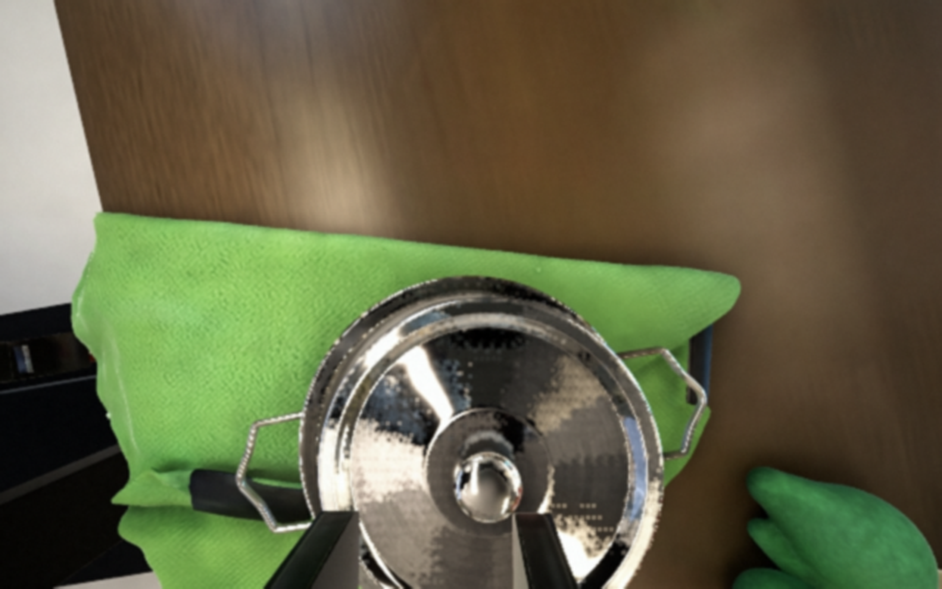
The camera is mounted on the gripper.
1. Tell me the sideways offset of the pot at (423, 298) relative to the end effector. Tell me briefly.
7 millimetres to the left or so.
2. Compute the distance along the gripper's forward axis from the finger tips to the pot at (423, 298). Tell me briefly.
28 millimetres more.
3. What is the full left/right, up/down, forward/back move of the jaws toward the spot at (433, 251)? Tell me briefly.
7 millimetres to the left, 70 millimetres up and 59 millimetres forward.
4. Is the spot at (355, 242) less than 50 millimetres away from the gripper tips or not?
No.
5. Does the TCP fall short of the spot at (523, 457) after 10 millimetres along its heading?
Yes.
